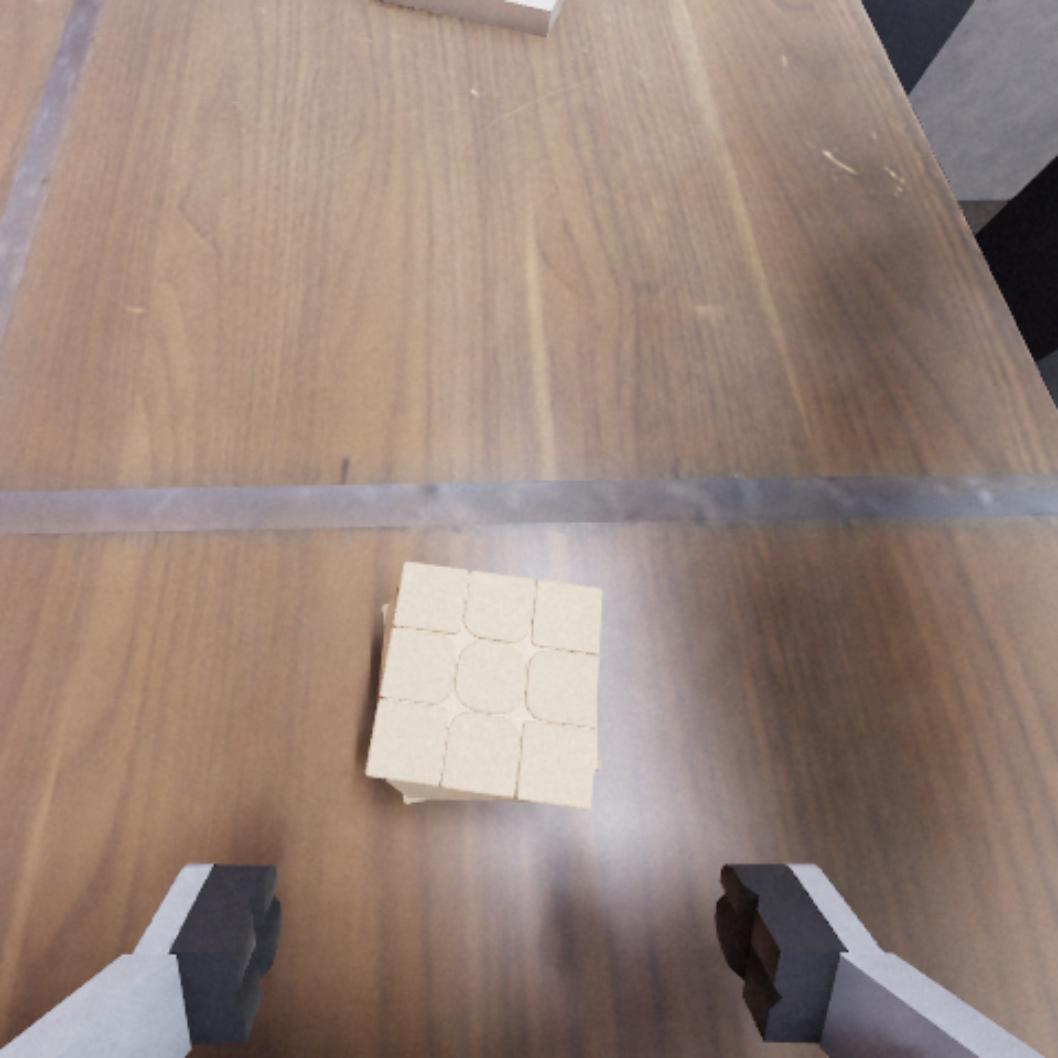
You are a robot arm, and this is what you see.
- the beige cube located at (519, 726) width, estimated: 0.055 meters
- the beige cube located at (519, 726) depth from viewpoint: 0.138 meters
